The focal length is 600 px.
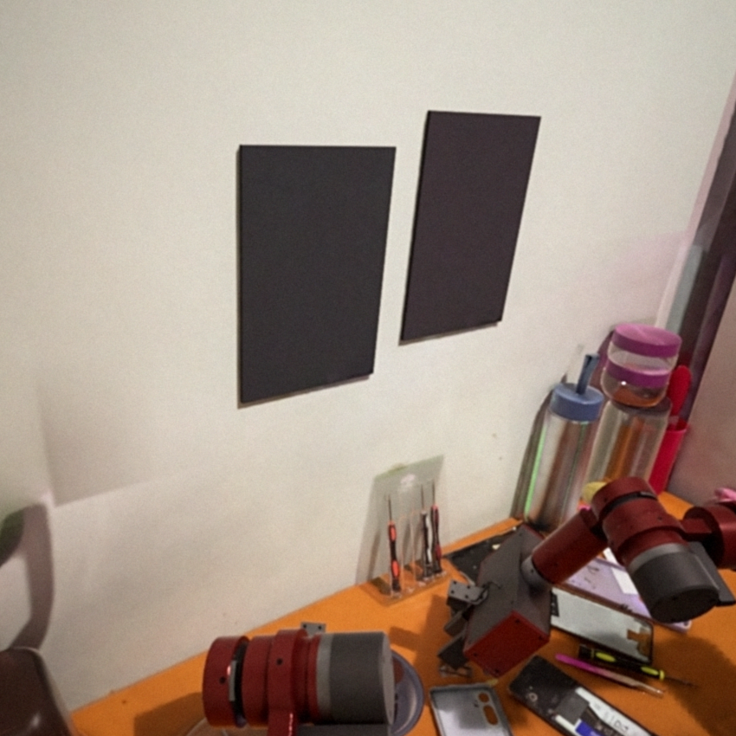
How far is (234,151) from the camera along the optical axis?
0.515 metres

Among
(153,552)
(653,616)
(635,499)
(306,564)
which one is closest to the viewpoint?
(653,616)

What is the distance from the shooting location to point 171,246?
1.680ft

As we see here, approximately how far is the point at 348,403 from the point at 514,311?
278 millimetres

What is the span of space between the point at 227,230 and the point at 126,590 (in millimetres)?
391

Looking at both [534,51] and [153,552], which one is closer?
[153,552]

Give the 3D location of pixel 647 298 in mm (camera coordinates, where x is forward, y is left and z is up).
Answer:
(1029, -453, 113)

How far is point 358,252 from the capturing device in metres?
0.629

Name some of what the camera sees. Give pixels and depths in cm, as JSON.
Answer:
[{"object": "clear blister pack", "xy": [422, 535], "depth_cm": 84.8}, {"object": "steel bottle", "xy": [561, 477], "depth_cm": 95.9}, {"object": "tub", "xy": [640, 349], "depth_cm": 93.6}, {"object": "grey phone display panel", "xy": [635, 631], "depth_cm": 82.2}]

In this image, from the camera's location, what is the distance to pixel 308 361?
0.643 meters

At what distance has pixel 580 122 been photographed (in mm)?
768

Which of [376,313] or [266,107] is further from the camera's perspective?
[376,313]

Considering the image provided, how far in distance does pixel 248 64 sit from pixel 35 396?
0.328 m

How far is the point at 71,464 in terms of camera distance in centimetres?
53.0

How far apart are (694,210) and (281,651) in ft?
3.148

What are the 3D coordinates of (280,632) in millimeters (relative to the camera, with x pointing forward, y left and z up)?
(399, 60, -178)

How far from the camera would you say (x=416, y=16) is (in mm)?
575

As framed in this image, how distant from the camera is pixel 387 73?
0.578m
